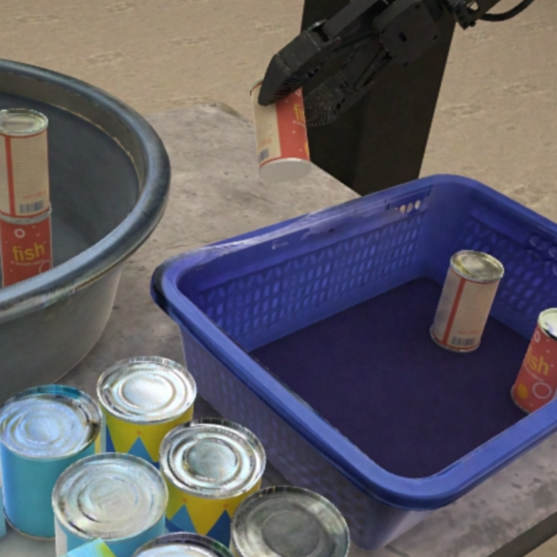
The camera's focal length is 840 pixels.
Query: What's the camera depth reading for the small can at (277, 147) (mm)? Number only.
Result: 781
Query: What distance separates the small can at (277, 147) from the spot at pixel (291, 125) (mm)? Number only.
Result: 26
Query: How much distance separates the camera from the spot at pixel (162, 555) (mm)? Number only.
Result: 506
